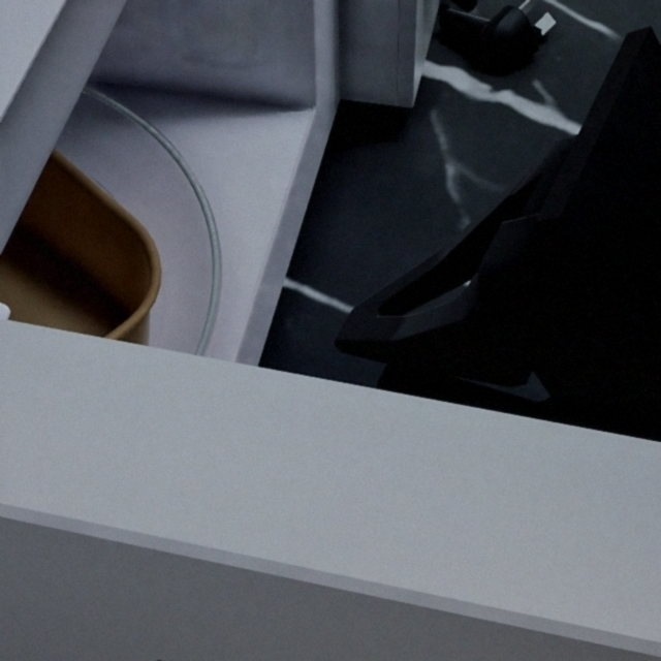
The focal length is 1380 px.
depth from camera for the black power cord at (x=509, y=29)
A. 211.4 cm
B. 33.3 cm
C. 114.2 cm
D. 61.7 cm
D.
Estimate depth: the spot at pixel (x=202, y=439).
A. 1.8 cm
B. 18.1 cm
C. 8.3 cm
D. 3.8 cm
B.
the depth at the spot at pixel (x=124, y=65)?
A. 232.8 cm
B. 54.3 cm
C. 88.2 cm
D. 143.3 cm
B.
